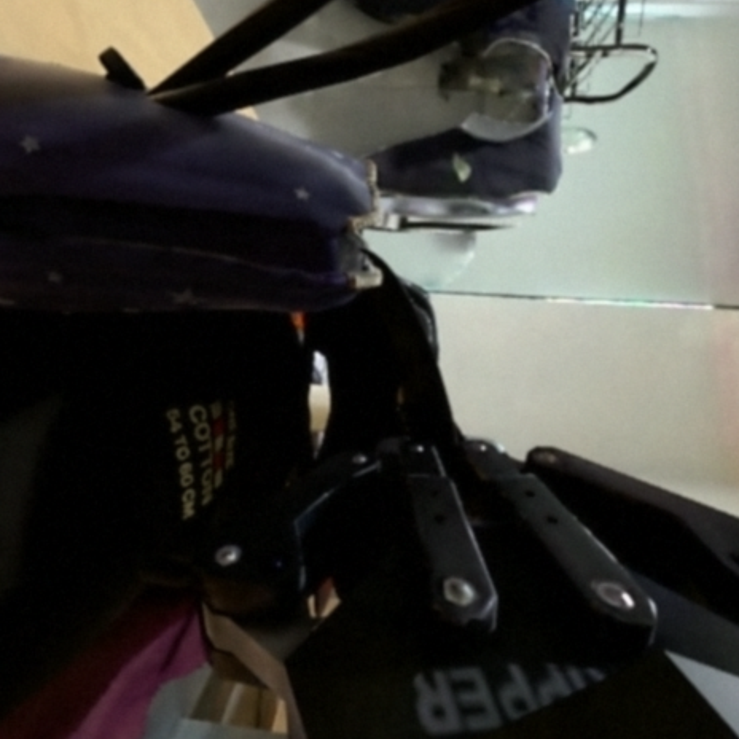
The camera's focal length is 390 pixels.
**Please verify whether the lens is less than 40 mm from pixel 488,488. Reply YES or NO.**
NO

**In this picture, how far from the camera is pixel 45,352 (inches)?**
~5.0 in

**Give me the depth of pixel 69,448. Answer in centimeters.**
~13.0 cm

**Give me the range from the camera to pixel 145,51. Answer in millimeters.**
~190 mm

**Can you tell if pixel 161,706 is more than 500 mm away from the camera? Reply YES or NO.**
NO

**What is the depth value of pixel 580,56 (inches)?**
~42.4 in

